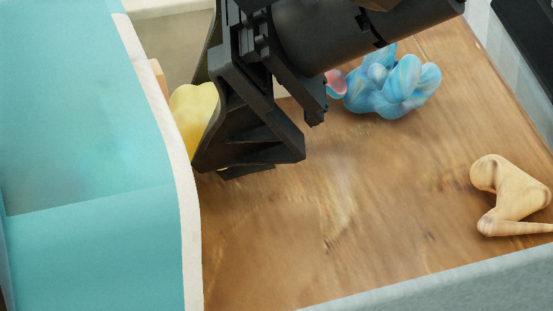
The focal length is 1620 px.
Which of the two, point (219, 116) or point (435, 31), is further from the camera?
point (435, 31)

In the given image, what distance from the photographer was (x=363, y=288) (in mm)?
1010

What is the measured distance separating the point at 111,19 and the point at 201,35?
0.138 m

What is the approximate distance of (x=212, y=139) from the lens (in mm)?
1021

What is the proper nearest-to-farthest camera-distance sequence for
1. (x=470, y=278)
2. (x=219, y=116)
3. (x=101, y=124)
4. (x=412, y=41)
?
1. (x=470, y=278)
2. (x=101, y=124)
3. (x=219, y=116)
4. (x=412, y=41)

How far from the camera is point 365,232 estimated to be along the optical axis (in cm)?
104.9

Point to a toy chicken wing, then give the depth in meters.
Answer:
[531,196], 1.048 meters

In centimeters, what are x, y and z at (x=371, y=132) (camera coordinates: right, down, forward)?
(6.6, -1.6, 112.7)

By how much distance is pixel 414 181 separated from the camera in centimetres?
108.8

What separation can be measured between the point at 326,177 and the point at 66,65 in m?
0.229

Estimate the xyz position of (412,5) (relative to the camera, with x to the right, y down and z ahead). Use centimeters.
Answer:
(7.9, -8.8, 94.8)

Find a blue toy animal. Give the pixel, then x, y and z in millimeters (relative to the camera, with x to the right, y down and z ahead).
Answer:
(414,83), at (94, -49, 1100)

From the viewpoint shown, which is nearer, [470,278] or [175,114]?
[470,278]

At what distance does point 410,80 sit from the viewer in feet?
3.601

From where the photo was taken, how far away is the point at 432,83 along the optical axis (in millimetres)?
1124

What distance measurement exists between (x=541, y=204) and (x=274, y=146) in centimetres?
18.0

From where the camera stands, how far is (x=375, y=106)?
112.0 centimetres

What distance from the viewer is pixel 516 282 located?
84.1 cm

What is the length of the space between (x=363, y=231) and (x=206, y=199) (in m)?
0.107
